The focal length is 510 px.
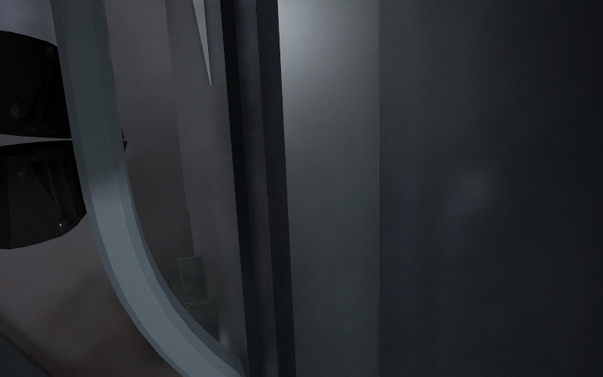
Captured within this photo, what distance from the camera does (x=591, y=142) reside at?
11.9 cm

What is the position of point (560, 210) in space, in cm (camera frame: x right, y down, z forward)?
(6.1, 0.5, 12.1)

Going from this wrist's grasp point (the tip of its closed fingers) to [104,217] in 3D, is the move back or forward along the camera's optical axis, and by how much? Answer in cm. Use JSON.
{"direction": "back", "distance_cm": 6.2}

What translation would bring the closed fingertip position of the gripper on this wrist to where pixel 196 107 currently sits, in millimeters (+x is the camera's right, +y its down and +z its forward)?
(36, -13, 10)

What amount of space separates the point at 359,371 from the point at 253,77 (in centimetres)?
6.7

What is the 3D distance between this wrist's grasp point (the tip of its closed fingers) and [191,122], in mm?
52

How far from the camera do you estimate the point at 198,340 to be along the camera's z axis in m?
0.134

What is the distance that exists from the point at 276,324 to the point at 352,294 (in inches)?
0.68

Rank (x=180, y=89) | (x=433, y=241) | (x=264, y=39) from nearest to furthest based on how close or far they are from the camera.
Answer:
1. (x=264, y=39)
2. (x=433, y=241)
3. (x=180, y=89)

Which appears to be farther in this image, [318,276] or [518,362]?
[518,362]

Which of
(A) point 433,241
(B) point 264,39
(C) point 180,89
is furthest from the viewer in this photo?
(C) point 180,89

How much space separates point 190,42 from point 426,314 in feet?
0.413

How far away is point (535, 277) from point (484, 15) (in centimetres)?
6.3

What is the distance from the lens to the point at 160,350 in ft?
0.430

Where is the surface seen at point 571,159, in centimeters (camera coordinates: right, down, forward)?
(6.2, -0.7, 11.8)

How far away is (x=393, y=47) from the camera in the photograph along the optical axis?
0.324 ft

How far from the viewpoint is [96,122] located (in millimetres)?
112

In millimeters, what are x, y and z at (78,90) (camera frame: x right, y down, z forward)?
(-48, -21, 110)

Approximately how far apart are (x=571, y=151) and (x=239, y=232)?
3.13 inches

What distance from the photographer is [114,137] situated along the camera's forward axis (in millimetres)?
115

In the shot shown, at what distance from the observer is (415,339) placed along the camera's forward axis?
4.65 inches

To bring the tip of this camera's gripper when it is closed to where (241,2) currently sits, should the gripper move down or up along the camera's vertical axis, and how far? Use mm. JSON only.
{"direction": "up", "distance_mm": 20}

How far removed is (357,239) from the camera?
10.5 centimetres

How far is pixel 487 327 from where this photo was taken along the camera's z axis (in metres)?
0.124

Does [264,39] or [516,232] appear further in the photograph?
[516,232]

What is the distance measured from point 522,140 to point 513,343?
51mm
